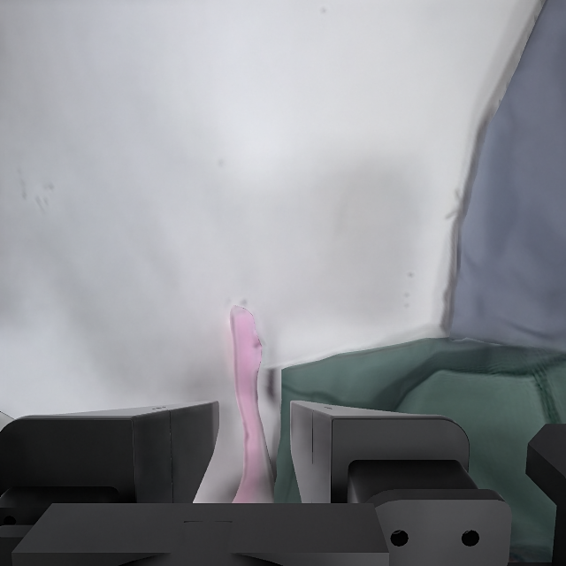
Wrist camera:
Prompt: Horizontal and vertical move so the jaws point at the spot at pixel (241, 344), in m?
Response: 0.007 to the left, 0.018 up

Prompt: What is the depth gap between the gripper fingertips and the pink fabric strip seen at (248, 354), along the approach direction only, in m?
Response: 0.025

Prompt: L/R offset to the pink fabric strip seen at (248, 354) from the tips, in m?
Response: 0.004 to the left

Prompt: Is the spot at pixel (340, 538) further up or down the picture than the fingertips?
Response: down

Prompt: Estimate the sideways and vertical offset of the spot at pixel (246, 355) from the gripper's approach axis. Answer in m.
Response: 0.005 to the left, 0.014 up

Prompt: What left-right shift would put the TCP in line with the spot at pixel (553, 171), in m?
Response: 0.108 to the right

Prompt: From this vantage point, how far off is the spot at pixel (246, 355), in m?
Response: 0.186

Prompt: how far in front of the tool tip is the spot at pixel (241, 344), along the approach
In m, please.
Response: 0.025

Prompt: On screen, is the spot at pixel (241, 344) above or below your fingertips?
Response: above

